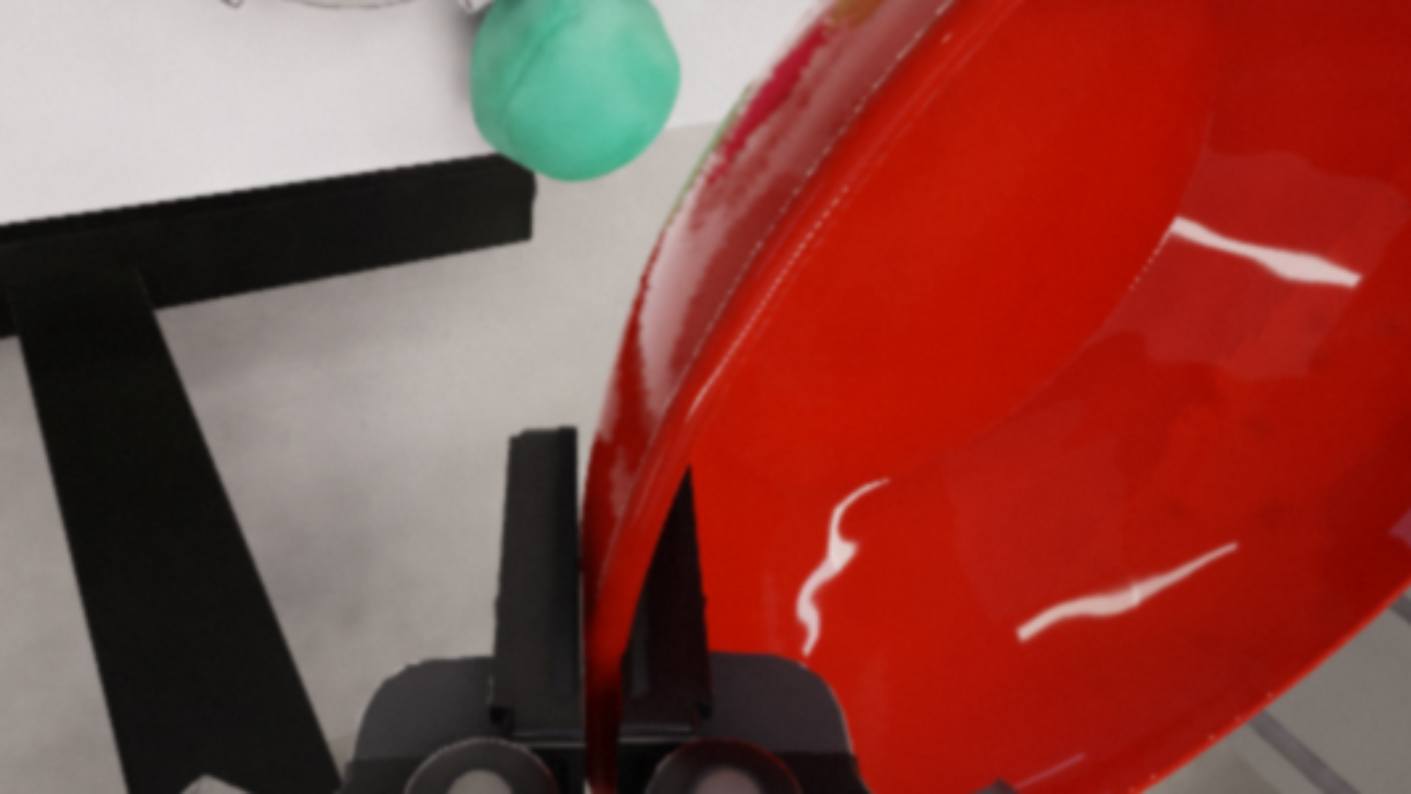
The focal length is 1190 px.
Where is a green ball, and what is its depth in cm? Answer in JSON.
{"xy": [578, 64], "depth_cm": 34.3}
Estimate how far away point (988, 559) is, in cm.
19.3
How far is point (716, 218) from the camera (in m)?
0.091
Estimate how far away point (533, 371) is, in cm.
107.7
